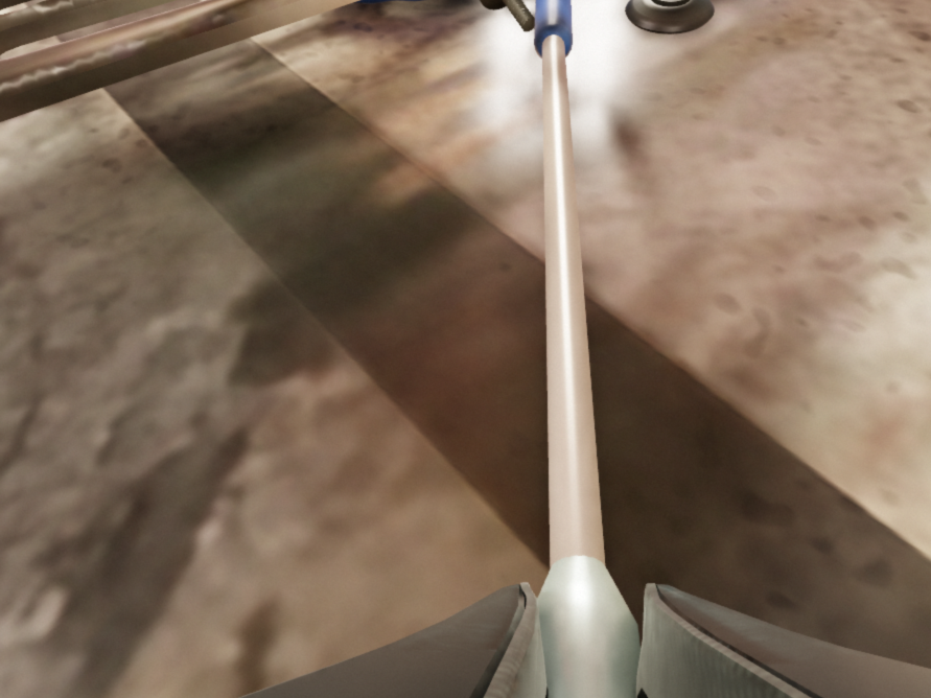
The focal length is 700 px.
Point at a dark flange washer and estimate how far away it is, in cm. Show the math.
Position in the image: (681, 4)
Edge pixels: (624, 8), (714, 8)
Apparent size = 714 − 624 = 90 px
Actual size ≈ 3.2 cm
Distance = focal length × actual size ÷ apparent size = 700 × 3.2 ÷ 90 = 24.9 cm
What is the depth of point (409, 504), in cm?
14.5
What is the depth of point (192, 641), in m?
0.130
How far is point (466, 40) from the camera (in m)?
0.257
